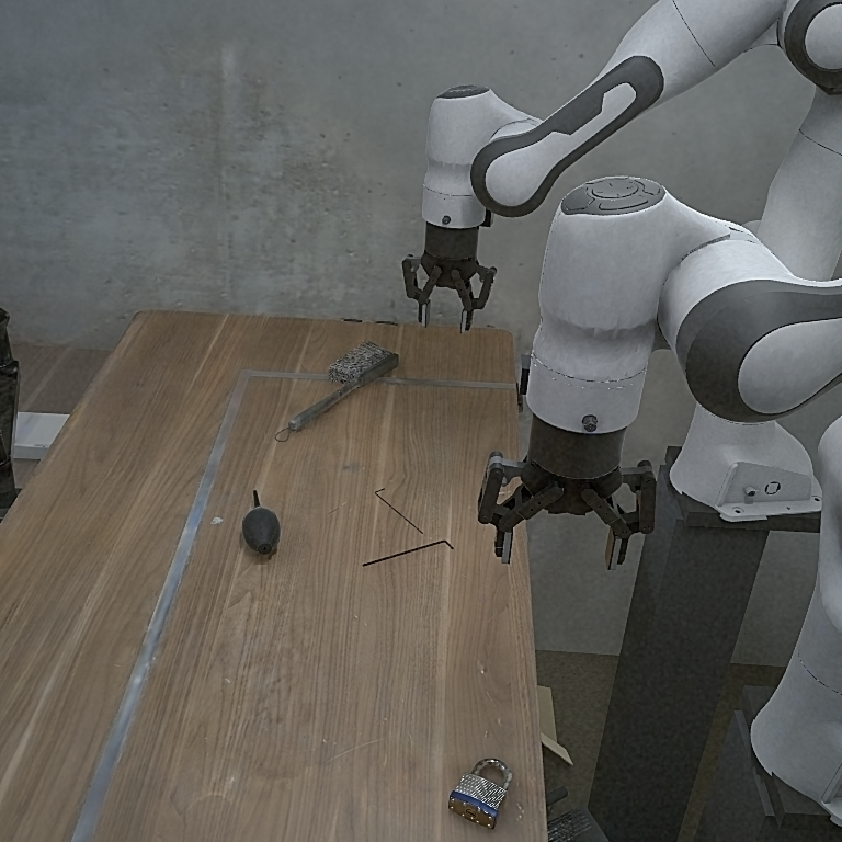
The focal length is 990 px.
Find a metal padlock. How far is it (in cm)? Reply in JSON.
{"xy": [475, 799], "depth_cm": 99.9}
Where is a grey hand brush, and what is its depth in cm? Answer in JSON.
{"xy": [377, 362], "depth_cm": 175.2}
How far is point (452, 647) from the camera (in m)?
1.213
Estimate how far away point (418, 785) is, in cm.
104.3
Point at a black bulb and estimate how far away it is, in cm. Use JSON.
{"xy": [261, 537], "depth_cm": 131.1}
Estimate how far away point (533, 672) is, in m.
1.184
